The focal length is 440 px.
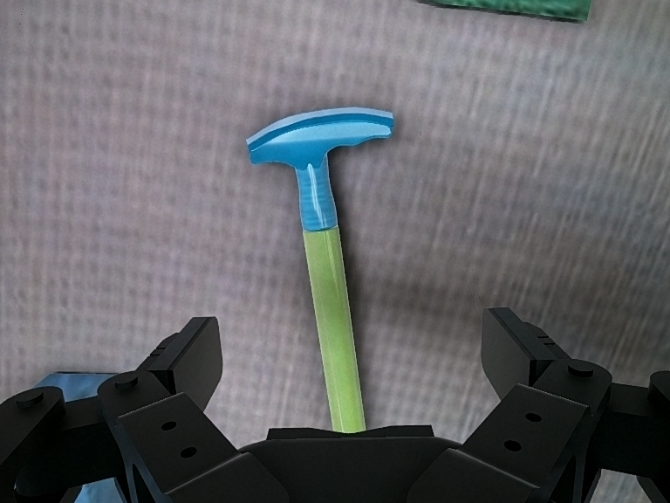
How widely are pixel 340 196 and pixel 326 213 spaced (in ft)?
0.075

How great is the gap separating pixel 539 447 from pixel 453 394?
0.214 meters

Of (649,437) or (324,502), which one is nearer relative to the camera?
(324,502)

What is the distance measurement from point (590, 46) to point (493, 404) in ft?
0.665

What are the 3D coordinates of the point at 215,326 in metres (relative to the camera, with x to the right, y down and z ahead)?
(-0.038, 0.024, 0.141)

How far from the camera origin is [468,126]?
9.03 inches

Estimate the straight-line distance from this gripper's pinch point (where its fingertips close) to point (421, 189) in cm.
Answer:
11.5

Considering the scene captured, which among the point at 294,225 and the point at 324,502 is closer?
the point at 324,502

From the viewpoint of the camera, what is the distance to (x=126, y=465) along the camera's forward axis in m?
0.083

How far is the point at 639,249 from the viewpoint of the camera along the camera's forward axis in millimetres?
242

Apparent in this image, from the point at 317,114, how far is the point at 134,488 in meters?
0.170

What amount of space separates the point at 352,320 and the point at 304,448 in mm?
182

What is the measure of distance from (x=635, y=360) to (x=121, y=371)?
1.010ft

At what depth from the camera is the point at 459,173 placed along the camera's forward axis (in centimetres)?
23.6

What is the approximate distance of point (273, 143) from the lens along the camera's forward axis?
213 millimetres

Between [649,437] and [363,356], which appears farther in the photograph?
[363,356]

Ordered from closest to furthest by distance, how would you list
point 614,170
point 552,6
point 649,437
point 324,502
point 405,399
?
point 324,502, point 649,437, point 552,6, point 614,170, point 405,399

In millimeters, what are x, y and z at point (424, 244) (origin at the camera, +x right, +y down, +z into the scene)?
(50, -4, 246)

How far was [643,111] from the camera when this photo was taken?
224 millimetres

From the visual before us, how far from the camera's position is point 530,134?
0.752 ft

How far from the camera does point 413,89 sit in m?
0.226

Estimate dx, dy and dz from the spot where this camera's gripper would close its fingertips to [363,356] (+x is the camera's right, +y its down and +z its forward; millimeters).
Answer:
(12, 36, 115)

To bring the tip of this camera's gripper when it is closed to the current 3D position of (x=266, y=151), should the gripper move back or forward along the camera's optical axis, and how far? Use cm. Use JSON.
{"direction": "forward", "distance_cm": 6.5}

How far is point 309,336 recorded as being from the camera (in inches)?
10.35

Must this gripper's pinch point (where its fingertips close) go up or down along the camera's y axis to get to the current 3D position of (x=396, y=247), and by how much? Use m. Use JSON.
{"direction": "up", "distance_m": 0.029}

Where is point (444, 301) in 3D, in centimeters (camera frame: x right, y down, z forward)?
(6.3, 2.9, 25.4)

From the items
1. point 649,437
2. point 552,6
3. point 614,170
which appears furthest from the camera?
point 614,170
